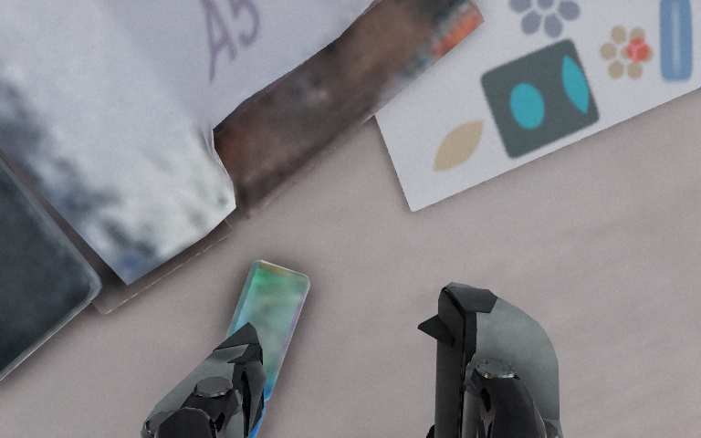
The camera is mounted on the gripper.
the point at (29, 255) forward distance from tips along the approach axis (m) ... 0.036
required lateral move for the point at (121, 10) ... left
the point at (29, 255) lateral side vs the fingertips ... left
